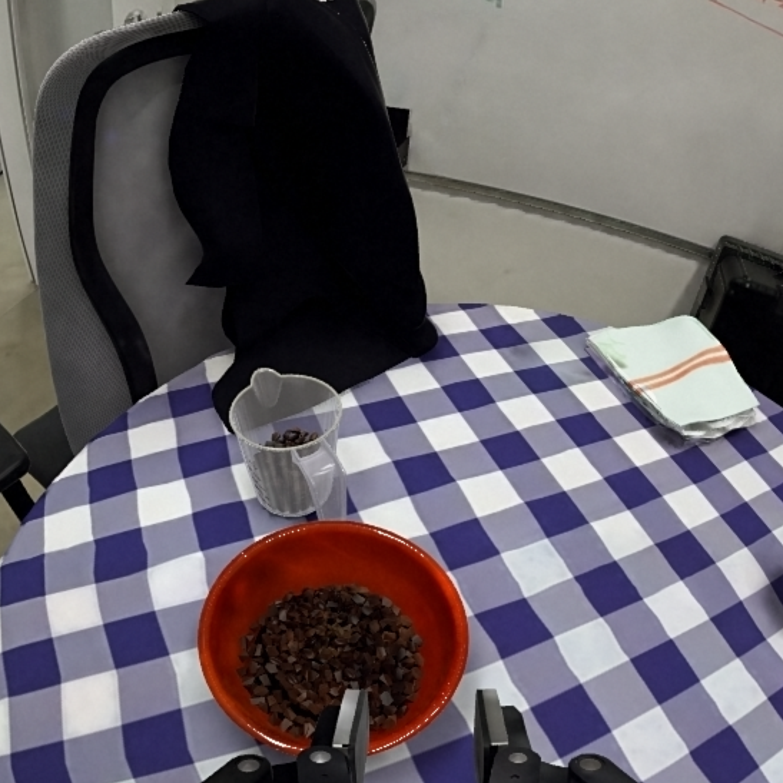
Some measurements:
<question>Along the gripper's forward direction, how far do the fingertips have left to the dark brown chunks located at (x=299, y=706)? Report lengths in millimetres.</question>
<answer>approximately 153 mm</answer>
<question>Which is closer to your fingertips, the red bowl located at (x=387, y=554) or the clear measuring cup located at (x=287, y=488)?</question>
<answer>the red bowl</answer>
<question>The gripper tips — how far from the spot at pixel (x=72, y=119)? Report lengths in millimetres.</question>
<answer>approximately 438 mm</answer>
<question>left/right distance from the fingertips to the dark brown chunks located at (x=299, y=706)
Report lengths in millimetres.</question>
<answer>left by 76 mm</answer>
<question>Along the gripper's forward direction, how far do the fingertips have left to the spot at pixel (x=80, y=597)? Report lengths in millimetres.</question>
<answer>approximately 209 mm</answer>
<question>sideways offset the spot at pixel (x=80, y=597) vs gripper
Report lengths in millimetres.</question>
<answer>left by 258 mm</answer>
